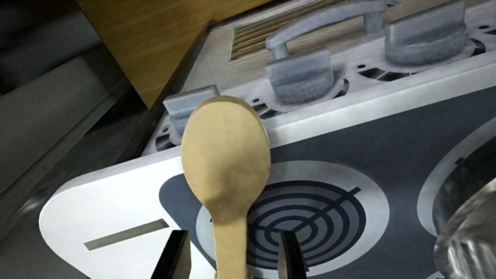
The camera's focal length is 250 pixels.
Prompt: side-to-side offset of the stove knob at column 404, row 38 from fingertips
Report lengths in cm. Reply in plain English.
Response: From here, 9.5 cm right.

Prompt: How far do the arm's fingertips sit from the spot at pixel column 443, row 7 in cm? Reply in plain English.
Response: roughly 16.4 cm

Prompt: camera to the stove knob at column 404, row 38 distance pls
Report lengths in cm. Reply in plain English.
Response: I'd estimate 13.9 cm.

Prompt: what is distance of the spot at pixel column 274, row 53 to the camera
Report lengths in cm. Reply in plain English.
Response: Close to 21.2 cm.

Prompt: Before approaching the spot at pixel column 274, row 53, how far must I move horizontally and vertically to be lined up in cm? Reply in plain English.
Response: Just 2.9 cm right and 8.9 cm up.

